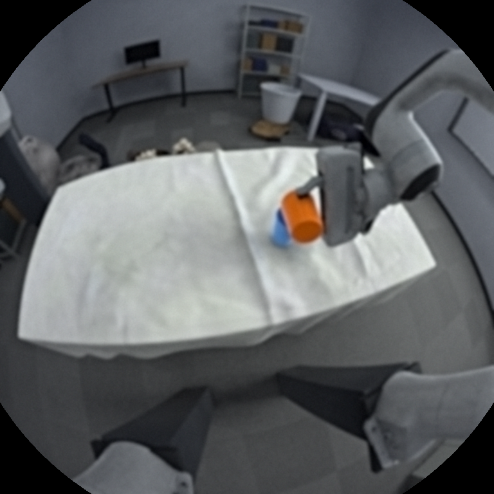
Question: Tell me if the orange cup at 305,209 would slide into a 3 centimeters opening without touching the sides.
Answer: No.

